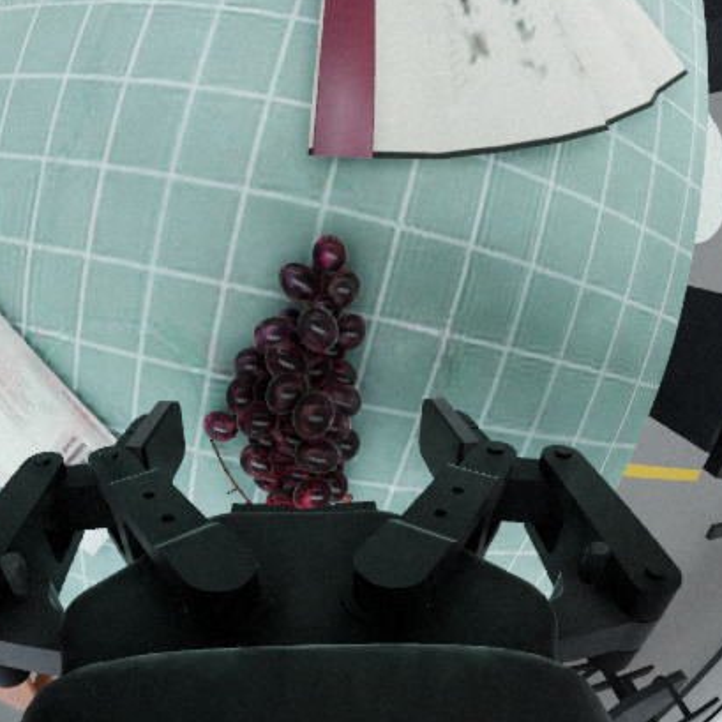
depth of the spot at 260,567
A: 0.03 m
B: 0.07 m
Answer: B
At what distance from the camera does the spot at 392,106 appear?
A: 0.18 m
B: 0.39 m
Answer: A
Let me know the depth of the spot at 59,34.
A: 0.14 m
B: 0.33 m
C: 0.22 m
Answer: A
